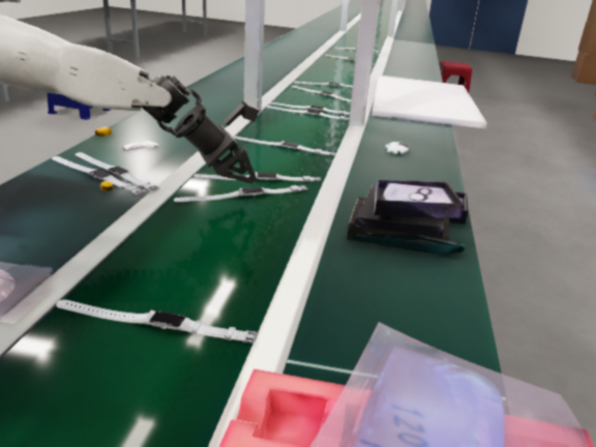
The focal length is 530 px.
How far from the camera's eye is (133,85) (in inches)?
34.70

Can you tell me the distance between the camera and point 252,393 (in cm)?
54.6

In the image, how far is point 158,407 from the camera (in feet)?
1.91

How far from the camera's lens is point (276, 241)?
922mm

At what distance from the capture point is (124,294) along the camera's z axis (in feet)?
2.50

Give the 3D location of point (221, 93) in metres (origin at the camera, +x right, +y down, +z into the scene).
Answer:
(-0.254, -0.436, 1.801)

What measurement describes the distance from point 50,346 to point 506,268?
7.261 feet

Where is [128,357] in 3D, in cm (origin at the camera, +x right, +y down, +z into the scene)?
(-20.1, 16.0, 64.9)

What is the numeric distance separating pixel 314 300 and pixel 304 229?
21.6cm

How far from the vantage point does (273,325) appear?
71.0cm

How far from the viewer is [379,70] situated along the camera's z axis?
2.37m

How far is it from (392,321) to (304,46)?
2.38 metres

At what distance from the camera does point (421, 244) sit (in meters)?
0.91

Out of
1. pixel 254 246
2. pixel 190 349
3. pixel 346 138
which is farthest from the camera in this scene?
pixel 346 138

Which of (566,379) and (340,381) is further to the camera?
(566,379)

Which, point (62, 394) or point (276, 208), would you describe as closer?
point (62, 394)

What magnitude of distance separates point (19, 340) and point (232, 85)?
140.9 centimetres
